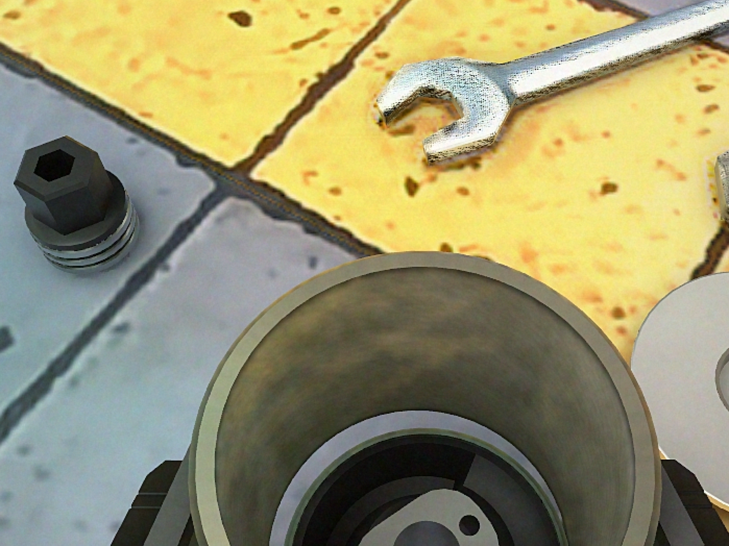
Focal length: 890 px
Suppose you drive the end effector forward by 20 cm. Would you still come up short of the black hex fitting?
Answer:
No
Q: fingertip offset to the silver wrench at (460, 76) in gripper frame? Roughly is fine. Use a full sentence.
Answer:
Your fingertips get to the silver wrench at (460, 76) if you move the hand 2 cm to the right, 6 cm up and 18 cm forward.
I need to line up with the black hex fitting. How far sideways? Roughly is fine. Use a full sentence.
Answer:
With respect to the gripper tips, the lateral displacement of the black hex fitting is 10 cm to the left.
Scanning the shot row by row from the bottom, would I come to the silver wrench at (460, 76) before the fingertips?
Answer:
No.
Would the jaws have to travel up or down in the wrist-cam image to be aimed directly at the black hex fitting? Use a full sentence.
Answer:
In the wrist camera image, pointing straight at the black hex fitting requires the gripper to move up.
